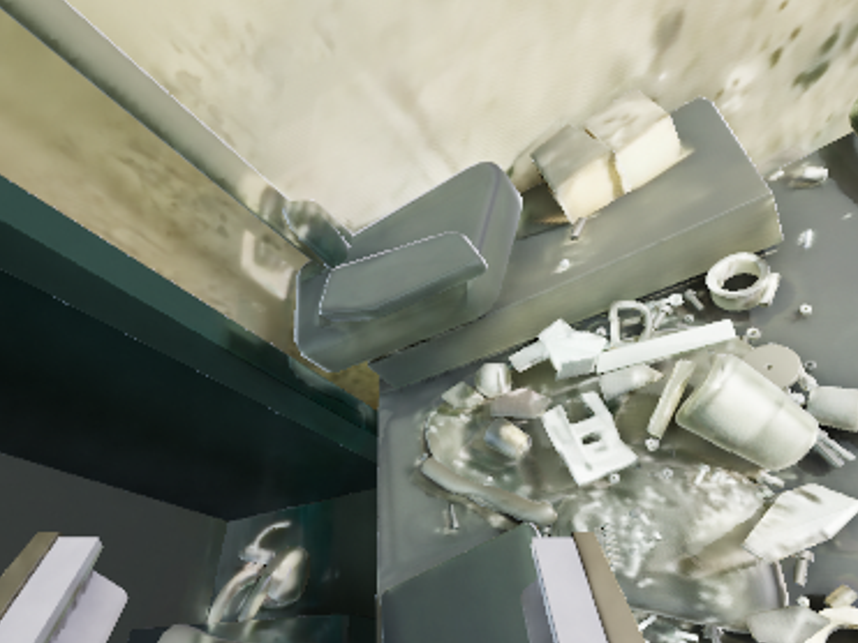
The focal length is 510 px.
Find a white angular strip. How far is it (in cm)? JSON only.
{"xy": [796, 507], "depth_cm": 18.7}
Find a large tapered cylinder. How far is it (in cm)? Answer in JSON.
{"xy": [759, 429], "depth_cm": 19.0}
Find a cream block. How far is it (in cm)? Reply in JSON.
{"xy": [620, 123], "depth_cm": 27.9}
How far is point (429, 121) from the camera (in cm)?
30.5
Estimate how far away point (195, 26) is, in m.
0.257
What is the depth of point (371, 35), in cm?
26.6
